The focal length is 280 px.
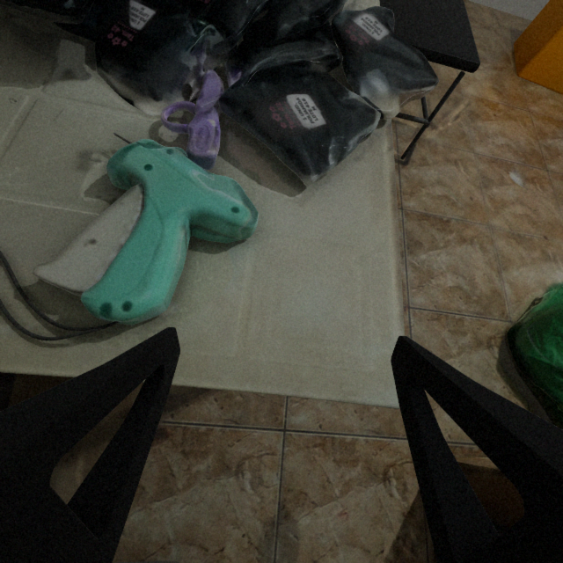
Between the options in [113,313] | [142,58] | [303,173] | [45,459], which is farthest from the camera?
[142,58]

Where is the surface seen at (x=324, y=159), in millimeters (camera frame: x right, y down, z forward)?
(38, -109, 249)

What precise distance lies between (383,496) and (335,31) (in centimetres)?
112.8

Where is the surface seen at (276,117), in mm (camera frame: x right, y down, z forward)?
(-4, -144, 244)

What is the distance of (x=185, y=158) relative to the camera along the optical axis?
21.8cm

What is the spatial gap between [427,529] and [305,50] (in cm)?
122.3

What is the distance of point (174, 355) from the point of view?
0.369ft

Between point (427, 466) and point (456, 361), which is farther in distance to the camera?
point (456, 361)

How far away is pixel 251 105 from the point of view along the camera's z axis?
0.790 ft

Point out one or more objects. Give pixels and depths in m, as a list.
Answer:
- bagged black garment (304, 109): 0.259 m
- purple thread snips (198, 150): 0.225 m

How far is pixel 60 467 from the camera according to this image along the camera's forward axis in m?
0.748

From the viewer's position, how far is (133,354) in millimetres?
87

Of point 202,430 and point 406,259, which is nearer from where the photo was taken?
point 202,430

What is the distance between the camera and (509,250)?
4.328 feet

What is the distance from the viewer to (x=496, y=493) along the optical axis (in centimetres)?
72.0

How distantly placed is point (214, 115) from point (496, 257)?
1.488 m

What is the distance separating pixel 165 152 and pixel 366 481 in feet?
3.412

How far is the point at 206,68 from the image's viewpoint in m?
0.267
